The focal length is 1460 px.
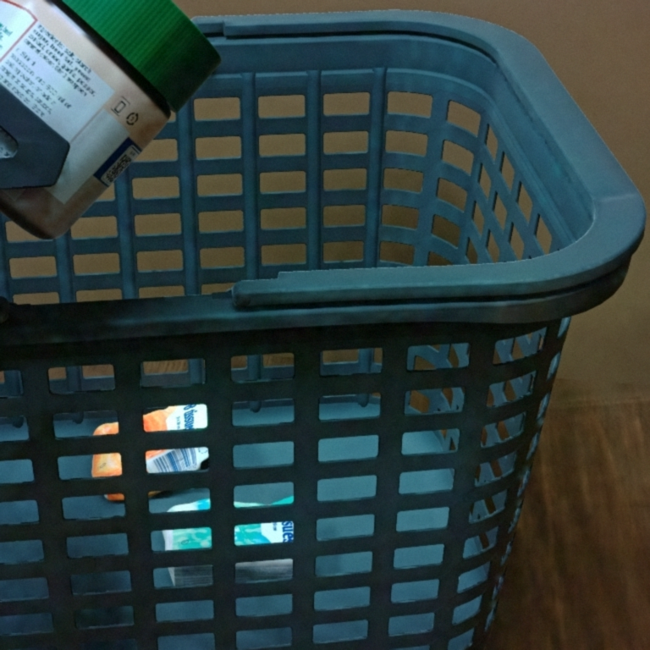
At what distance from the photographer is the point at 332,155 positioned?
831mm

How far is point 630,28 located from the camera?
880 millimetres

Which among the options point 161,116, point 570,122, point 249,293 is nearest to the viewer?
point 161,116

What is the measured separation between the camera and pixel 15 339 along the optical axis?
0.546 metres

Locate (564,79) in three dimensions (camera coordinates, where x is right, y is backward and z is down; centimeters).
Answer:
(14.8, -90.2, -15.1)

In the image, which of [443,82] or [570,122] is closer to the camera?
[570,122]

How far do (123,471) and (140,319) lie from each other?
0.089m

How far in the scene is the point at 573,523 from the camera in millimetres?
879

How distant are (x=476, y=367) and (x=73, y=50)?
233 millimetres

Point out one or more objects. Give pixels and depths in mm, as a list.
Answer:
- grey plastic basket (324,445): 894 mm

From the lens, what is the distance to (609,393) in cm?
99.8

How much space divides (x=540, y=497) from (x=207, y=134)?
30.2 centimetres

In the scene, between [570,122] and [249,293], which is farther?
[570,122]

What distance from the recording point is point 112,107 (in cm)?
45.5

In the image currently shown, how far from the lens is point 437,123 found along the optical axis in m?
0.817

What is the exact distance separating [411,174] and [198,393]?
39.2 cm

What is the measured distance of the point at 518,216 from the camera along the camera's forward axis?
72.5 centimetres

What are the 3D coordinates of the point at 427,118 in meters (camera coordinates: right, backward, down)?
(0.058, -0.819, -0.116)
